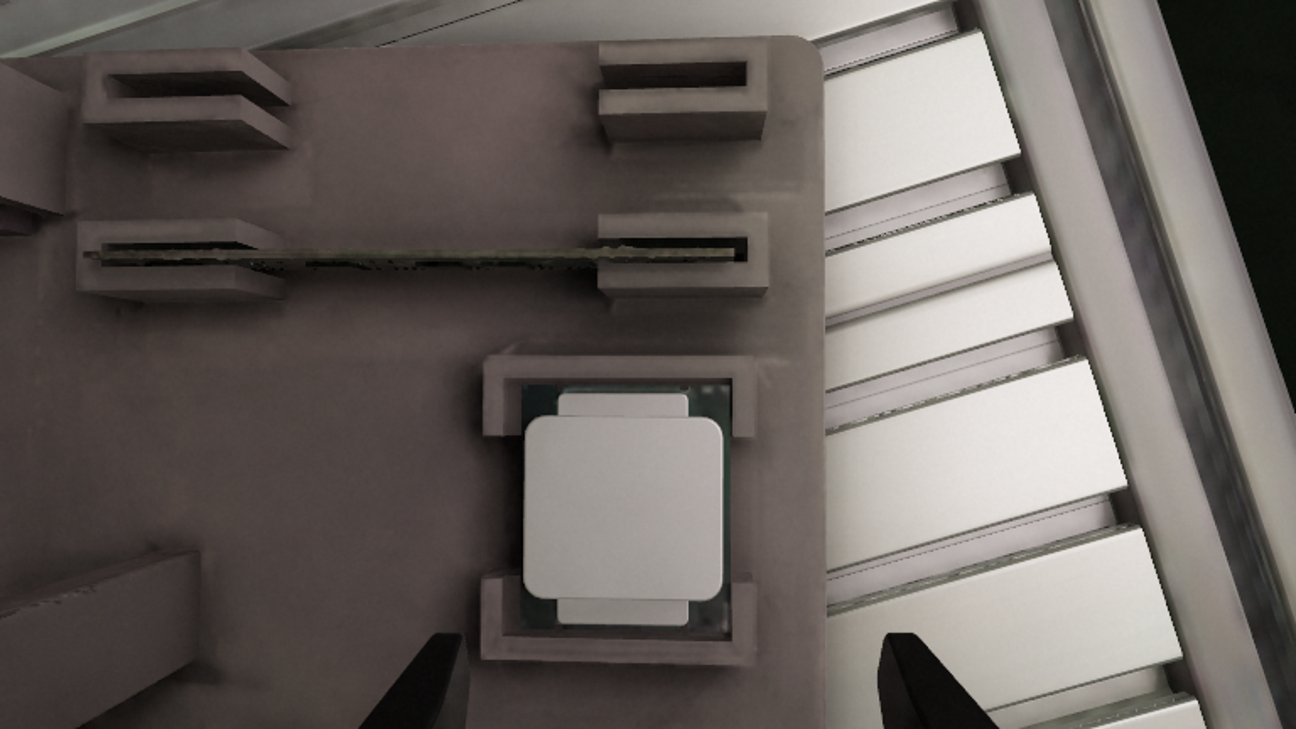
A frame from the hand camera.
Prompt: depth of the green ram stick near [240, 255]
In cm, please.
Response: 19.5 centimeters

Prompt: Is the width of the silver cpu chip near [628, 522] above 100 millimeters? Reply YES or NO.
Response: NO

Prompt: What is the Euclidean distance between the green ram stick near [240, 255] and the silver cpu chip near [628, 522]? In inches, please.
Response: 3.8 inches

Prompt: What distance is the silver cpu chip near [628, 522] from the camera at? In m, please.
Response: 0.202 meters

